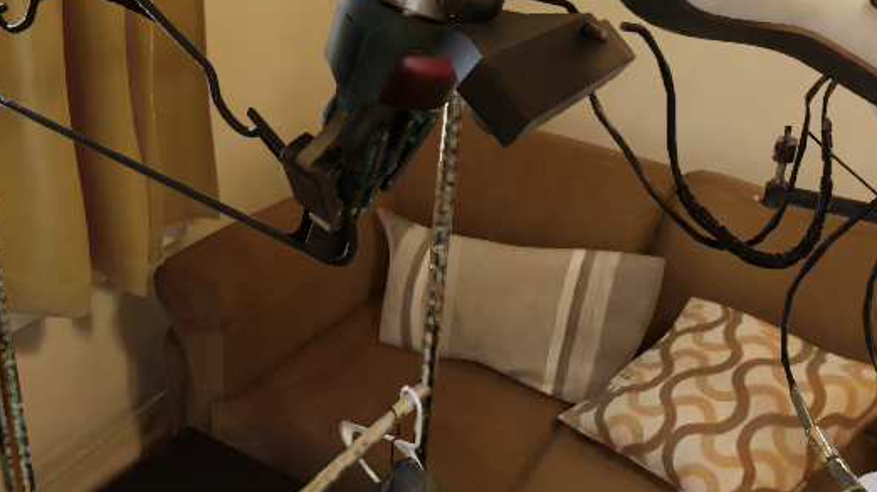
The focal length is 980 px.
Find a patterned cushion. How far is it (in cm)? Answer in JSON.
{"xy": [729, 435], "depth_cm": 182.3}
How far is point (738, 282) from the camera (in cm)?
210.0
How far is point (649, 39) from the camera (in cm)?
57.6
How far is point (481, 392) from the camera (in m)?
2.122
